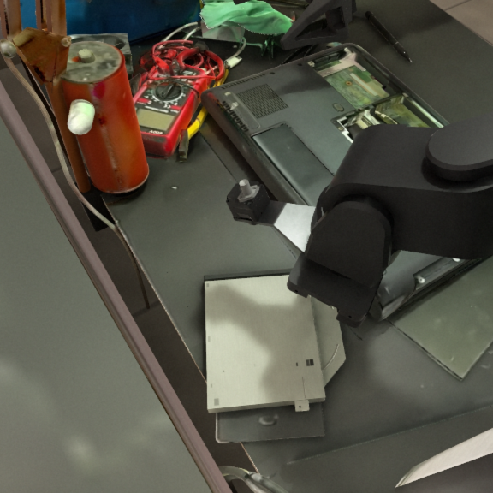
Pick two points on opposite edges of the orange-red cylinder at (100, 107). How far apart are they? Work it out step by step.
True span ≈ 16.0 cm
Opposite edges: (86, 41), (120, 196)
Span in pixels = √((120 − 86)² + (196 − 41)²) = 159 px
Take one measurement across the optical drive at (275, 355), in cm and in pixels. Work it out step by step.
True span ≈ 13.4 cm
Opposite edges: (273, 269), (277, 406)
Span in pixels = √((277 − 273)² + (406 − 269)²) = 137 px
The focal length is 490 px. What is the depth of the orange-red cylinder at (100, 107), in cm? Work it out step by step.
Distance = focal length × true span / span in pixels = 490 × 16.0 / 159 = 49.3 cm
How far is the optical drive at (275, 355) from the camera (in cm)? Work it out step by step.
Distance = focal length × true span / span in pixels = 490 × 13.4 / 137 = 47.9 cm
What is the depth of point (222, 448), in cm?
112.7
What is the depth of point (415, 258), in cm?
48.8
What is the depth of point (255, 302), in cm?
48.0
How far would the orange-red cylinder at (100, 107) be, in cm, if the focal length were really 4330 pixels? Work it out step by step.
Distance = focal length × true span / span in pixels = 4330 × 16.0 / 159 = 435.7 cm
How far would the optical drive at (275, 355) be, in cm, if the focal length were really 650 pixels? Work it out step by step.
Distance = focal length × true span / span in pixels = 650 × 13.4 / 137 = 63.6 cm
